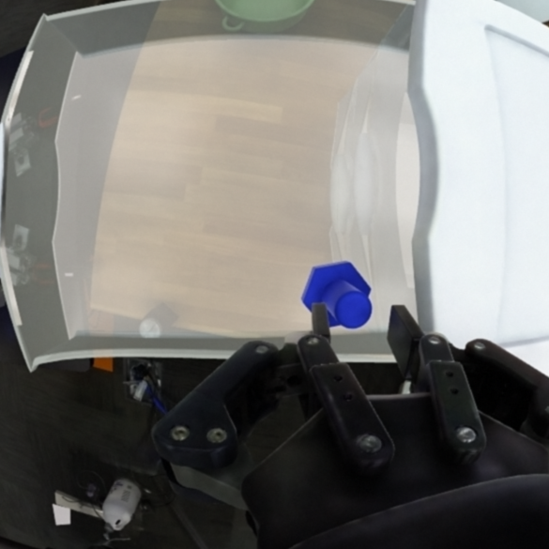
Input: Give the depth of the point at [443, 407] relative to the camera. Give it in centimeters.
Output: 7.5cm.
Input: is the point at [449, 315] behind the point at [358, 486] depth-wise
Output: Yes.
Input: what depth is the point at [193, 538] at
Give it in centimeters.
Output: 135.7cm.
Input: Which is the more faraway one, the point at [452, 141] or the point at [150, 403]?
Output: The point at [150, 403].
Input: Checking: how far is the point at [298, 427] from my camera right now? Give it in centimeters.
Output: 127.3cm.
